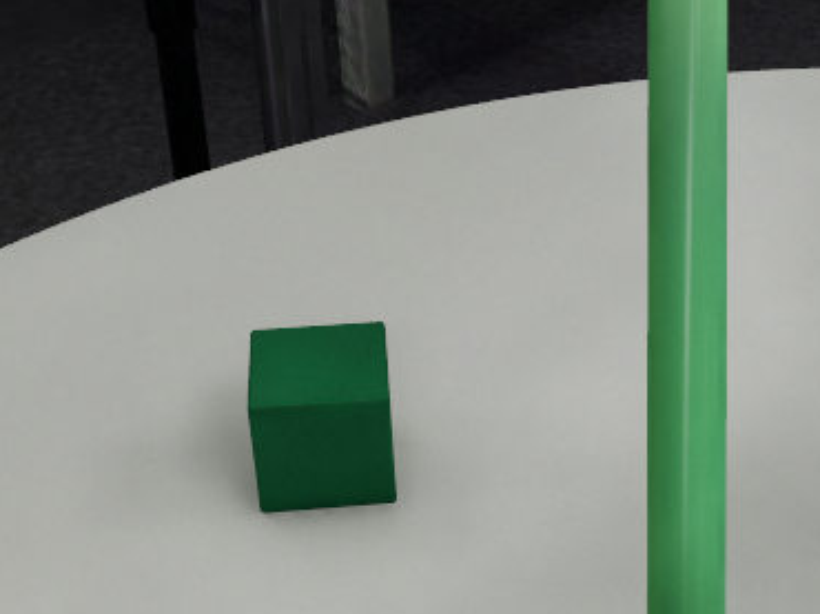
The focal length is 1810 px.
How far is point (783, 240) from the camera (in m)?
0.826
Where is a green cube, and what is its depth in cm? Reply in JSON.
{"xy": [300, 389], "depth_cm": 64.2}
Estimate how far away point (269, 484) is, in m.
0.653
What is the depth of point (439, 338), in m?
0.756
